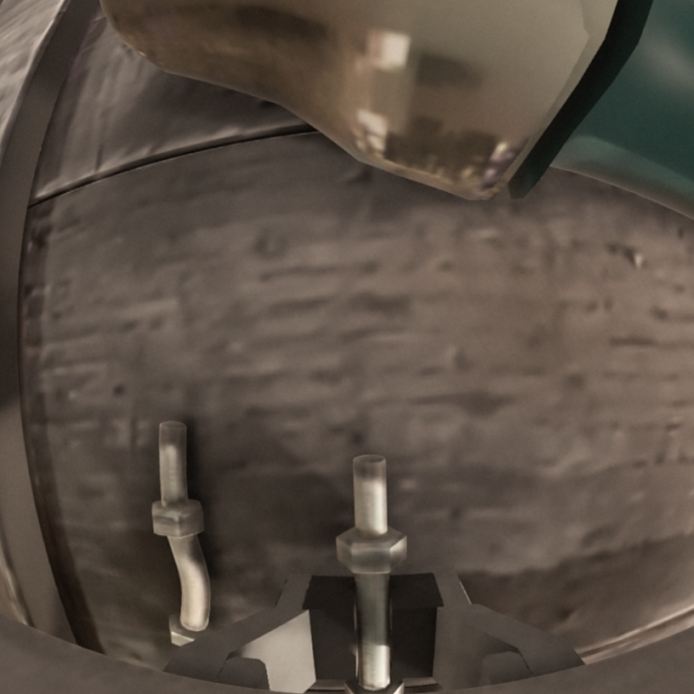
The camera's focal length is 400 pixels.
Query: Not the pixel distance, the real one: how far is the silver bolt at pixel (x=195, y=620) from the point at (x=406, y=222)? Answer in a sentence.
Result: A string stretched from the silver bolt at pixel (x=195, y=620) to the point at (x=406, y=222) would measure 11.2 cm.
Query: what depth is the point at (x=300, y=492) at
Answer in a sentence.
Result: In camera coordinates, the point at (x=300, y=492) has a depth of 8.8 cm.
Query: What's the camera's distance to the point at (x=515, y=254)? Answer in a sentence.
Result: The point at (x=515, y=254) sits 9.0 cm from the camera.
Query: Estimate depth: the silver bolt at pixel (x=195, y=620). Answer in a sentence.
Result: The camera sees the silver bolt at pixel (x=195, y=620) at a depth of 7.7 cm.
